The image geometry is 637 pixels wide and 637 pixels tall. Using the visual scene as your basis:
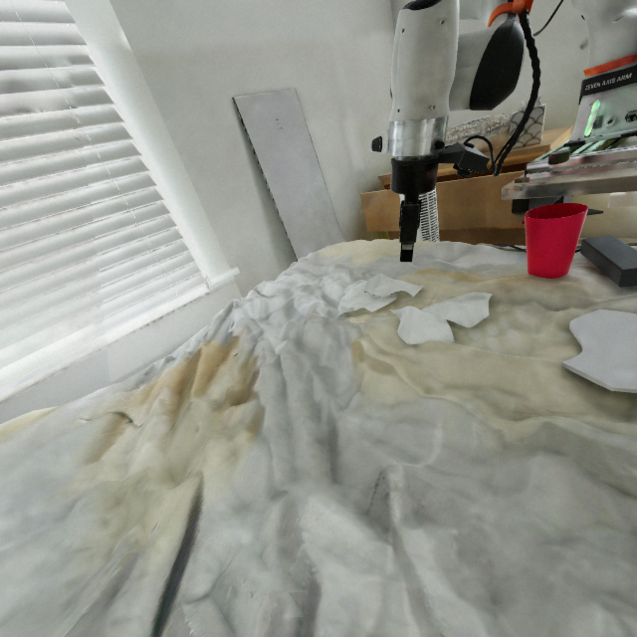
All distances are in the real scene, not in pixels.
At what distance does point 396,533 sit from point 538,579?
0.332 ft

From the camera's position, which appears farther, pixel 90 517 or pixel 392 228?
pixel 392 228

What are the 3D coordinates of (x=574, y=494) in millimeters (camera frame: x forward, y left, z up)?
(245, -216, -148)

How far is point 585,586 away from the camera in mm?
196

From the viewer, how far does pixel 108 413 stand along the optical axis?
0.564m

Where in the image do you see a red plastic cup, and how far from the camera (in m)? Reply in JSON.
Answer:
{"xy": [551, 260], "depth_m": 0.462}

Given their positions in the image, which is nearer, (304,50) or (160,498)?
(160,498)

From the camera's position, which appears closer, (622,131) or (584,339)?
(584,339)

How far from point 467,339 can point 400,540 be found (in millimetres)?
296

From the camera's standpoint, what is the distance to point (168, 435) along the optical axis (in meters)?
0.478

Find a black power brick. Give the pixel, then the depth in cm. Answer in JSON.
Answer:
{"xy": [600, 252], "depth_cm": 46.7}

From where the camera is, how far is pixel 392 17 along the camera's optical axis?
1677mm

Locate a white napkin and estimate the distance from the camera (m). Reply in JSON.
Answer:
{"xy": [358, 296], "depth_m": 0.612}

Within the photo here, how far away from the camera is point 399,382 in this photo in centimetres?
40.6

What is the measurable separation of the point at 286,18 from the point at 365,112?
23.45 inches

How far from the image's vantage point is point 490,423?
1.043ft

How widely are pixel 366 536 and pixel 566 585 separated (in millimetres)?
140

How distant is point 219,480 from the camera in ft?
1.136

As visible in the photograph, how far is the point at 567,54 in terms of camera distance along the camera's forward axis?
129.9 centimetres

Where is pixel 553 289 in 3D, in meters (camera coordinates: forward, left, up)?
(0.459, -0.373, 0.047)
